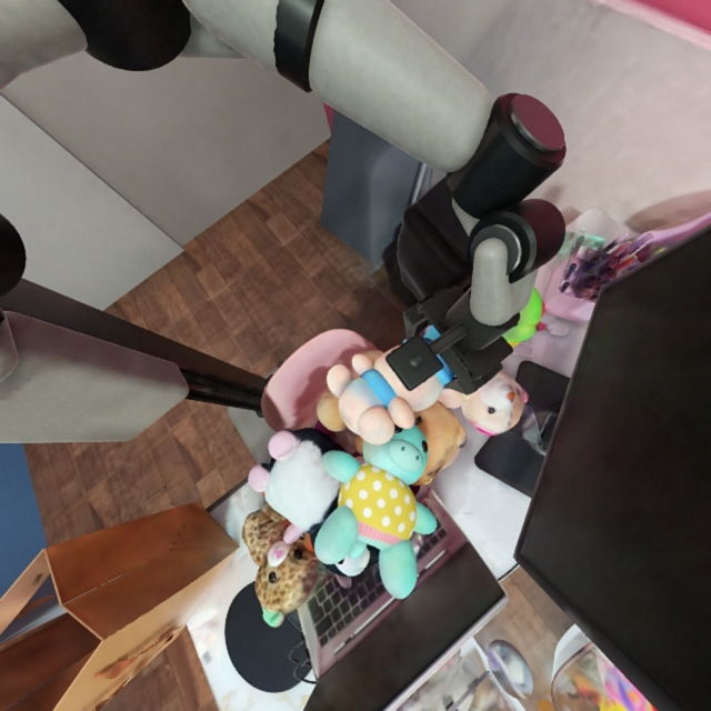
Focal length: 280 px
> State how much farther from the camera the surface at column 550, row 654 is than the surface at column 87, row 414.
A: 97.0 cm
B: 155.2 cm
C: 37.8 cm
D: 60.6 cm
D
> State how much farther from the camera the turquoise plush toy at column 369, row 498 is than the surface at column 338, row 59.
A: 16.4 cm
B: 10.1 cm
A
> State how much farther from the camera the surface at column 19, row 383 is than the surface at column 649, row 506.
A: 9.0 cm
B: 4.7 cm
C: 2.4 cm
A
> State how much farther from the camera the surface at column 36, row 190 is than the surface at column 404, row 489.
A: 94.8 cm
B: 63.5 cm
A
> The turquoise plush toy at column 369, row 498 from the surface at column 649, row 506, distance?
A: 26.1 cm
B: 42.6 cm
A
